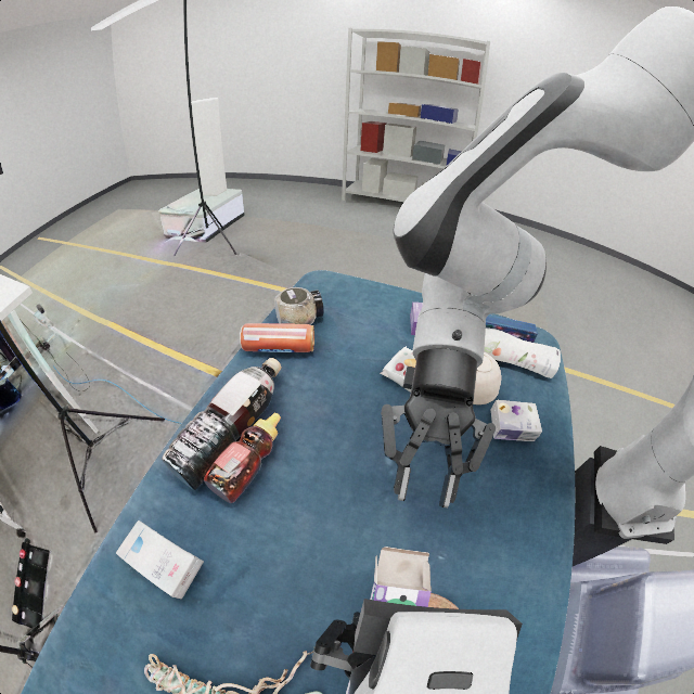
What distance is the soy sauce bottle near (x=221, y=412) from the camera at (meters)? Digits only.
0.490

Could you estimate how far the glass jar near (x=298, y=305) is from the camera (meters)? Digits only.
0.683

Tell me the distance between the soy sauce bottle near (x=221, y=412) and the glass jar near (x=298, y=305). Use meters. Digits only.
0.285

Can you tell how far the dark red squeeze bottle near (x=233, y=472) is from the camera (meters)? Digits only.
0.432

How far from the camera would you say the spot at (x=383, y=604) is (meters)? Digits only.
0.152

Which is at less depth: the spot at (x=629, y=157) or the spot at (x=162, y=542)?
spot at (x=629, y=157)

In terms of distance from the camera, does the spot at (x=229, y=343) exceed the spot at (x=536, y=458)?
Yep.

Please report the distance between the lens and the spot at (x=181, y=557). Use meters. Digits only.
0.346

